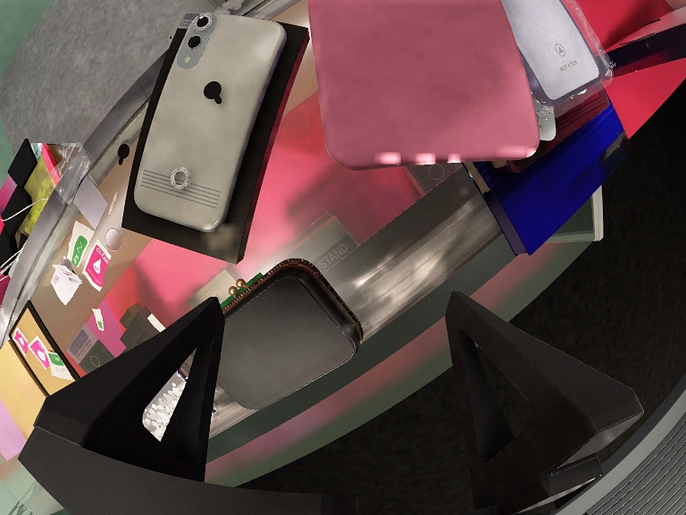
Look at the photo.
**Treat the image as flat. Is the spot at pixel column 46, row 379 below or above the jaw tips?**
below

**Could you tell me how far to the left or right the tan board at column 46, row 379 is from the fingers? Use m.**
0.360 m left

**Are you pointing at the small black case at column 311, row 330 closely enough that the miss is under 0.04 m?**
no

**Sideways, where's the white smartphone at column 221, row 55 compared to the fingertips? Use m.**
0.073 m left

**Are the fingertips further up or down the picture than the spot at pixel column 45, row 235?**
down

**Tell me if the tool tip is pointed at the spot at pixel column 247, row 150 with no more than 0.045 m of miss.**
no

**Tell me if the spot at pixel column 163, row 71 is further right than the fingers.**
no

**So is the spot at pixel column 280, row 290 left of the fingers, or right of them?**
left

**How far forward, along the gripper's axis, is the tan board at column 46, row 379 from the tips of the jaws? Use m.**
roughly 0.035 m

